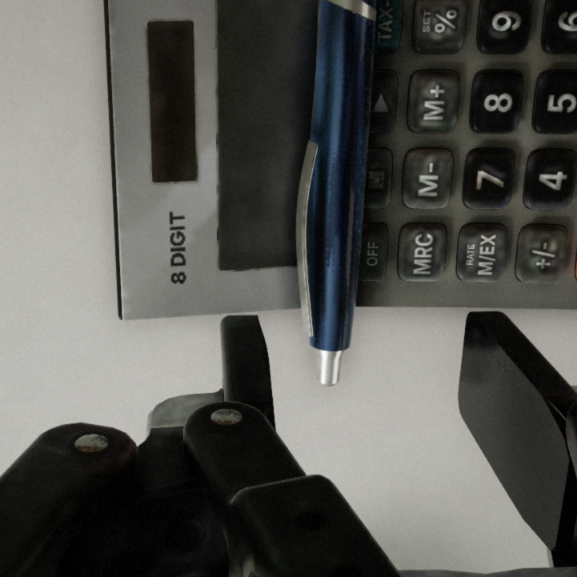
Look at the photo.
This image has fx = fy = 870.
Getting the fingertips onto the blue pen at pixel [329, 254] requires moving 0 cm to the left, 1 cm up and 4 cm forward.
The along-axis distance from the fingertips to the spot at pixel [559, 295] works out to 4 cm.
Relative to the end effector, the spot at pixel [559, 295] falls on the right.
